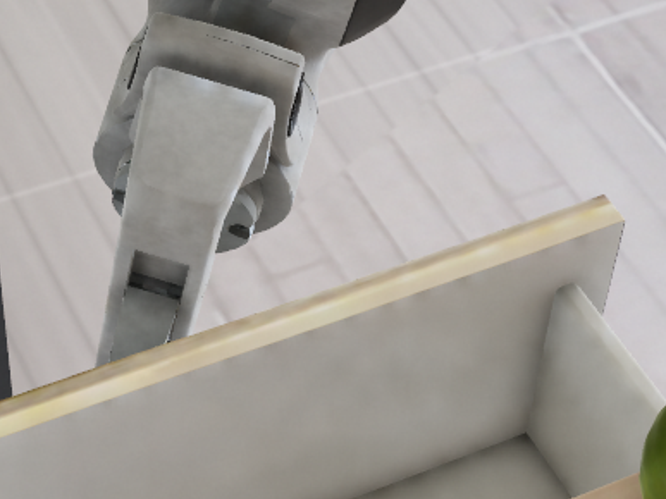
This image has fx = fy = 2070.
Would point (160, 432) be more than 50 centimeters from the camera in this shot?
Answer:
Yes
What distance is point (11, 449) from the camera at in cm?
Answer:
About 72.8 centimeters
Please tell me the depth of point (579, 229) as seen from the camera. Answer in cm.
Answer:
About 80.2 centimeters
